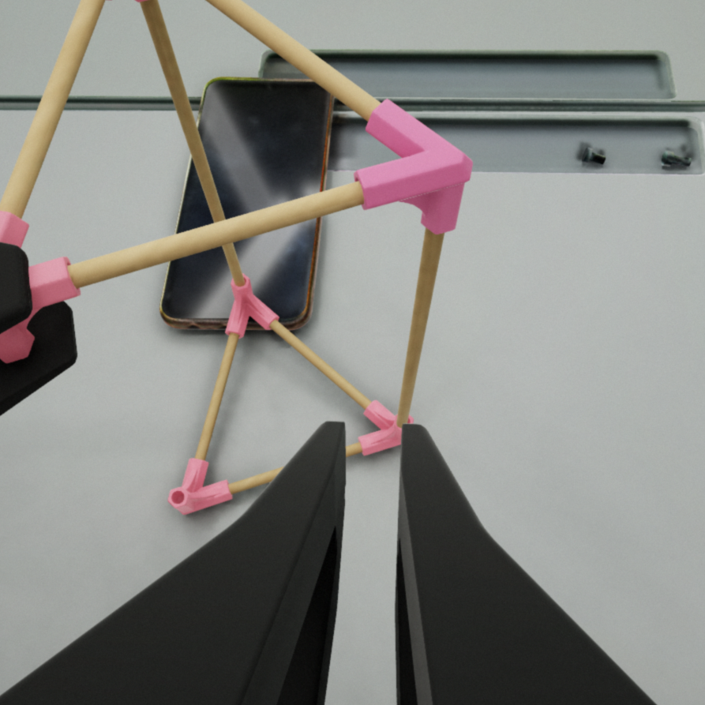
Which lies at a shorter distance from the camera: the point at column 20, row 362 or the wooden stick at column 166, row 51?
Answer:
the point at column 20, row 362
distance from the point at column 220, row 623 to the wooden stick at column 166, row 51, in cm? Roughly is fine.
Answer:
21 cm
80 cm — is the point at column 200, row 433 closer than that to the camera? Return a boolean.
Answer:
true
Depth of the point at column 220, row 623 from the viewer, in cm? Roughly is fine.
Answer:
6 cm
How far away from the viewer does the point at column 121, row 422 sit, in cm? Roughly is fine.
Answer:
39 cm
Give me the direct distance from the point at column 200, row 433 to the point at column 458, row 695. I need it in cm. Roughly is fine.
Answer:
34 cm
